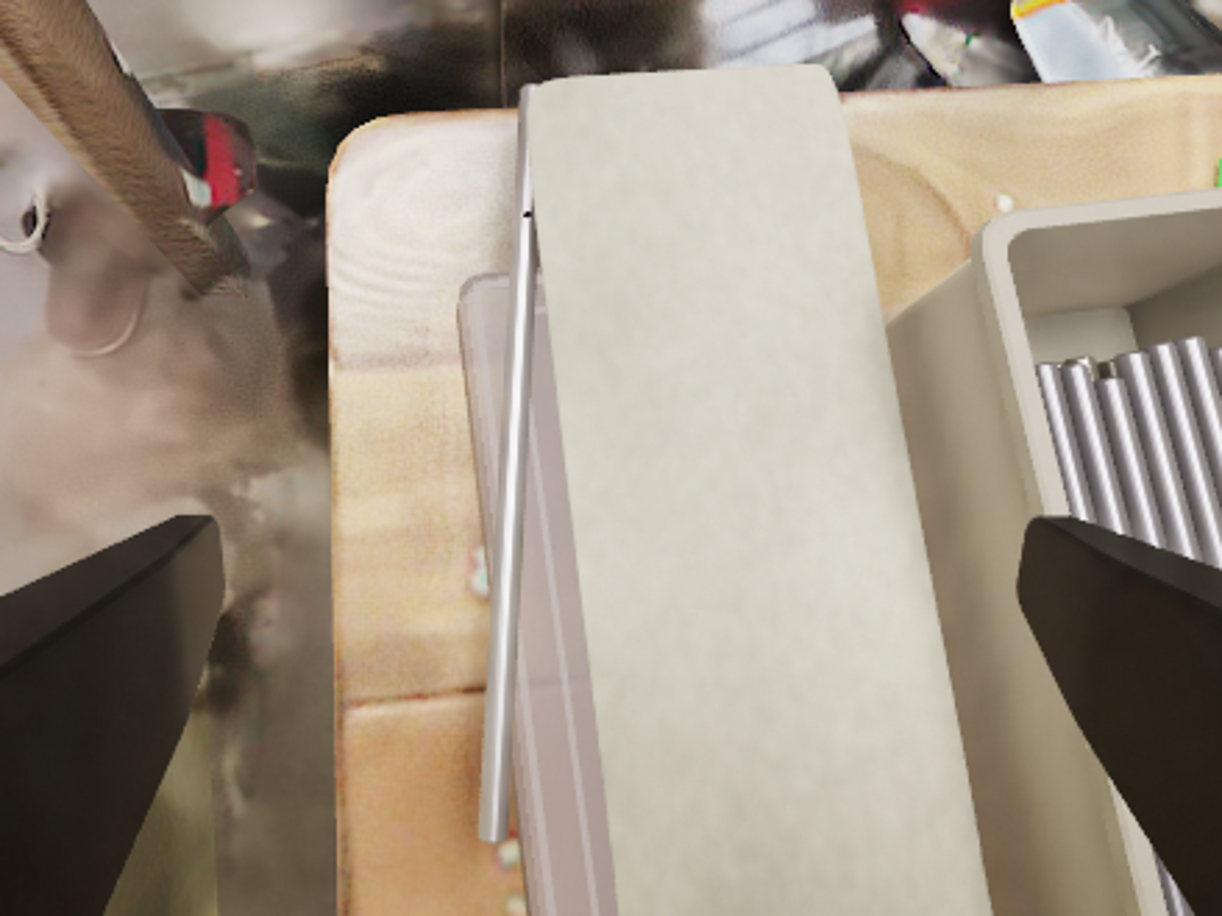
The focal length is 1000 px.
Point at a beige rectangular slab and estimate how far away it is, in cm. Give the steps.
Location: (725, 669)
Opposite edges: (582, 596), (926, 553)
Span in pixels = sqrt((926 - 582)^2 + (596 - 553)^2) = 347 px
Physical span ≈ 9.3 cm
Distance from the camera = focal length * physical span / span in pixels = 1000 * 9.3 / 347 = 26.8 cm
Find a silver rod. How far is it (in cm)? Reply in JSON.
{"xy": [1195, 366], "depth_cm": 25.2}
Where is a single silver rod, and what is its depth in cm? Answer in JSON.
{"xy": [502, 722], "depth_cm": 25.4}
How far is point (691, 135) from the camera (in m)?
0.282
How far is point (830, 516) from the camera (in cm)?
26.3
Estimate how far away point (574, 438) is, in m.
0.261
